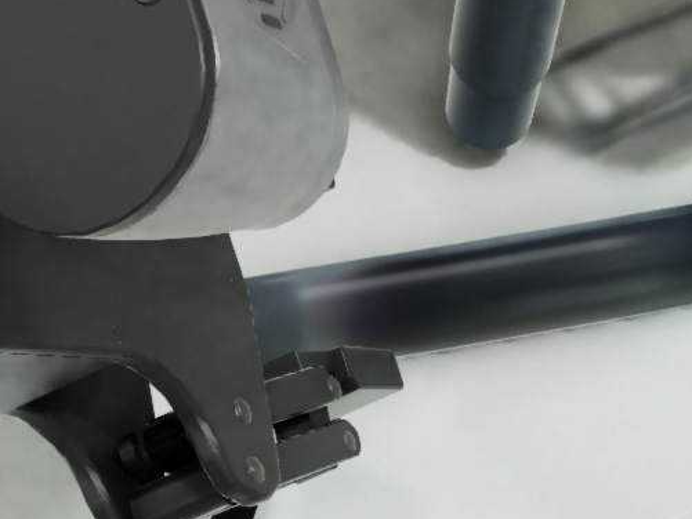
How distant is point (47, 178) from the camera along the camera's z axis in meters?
0.358

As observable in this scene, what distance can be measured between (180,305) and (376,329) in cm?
10.6

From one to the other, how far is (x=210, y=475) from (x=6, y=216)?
152mm

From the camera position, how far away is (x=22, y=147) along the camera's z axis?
0.360m

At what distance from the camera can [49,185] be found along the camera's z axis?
358 millimetres

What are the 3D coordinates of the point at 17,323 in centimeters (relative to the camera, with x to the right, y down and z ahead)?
(-4.7, 0.9, 47.0)

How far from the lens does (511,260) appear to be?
61.7 centimetres

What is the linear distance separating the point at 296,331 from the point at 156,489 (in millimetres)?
98

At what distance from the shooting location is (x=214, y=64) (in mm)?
351

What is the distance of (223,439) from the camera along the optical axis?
50.8 centimetres

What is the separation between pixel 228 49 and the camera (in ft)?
1.164

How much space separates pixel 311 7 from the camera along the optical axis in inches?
15.15

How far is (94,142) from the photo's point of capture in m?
0.355

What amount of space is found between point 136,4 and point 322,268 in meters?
0.261

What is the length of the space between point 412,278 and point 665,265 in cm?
5.0

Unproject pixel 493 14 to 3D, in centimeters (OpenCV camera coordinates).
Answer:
(2.7, -4.5, 60.3)

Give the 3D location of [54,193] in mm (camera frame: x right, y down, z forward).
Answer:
(-32, -7, 357)

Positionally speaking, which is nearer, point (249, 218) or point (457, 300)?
point (249, 218)
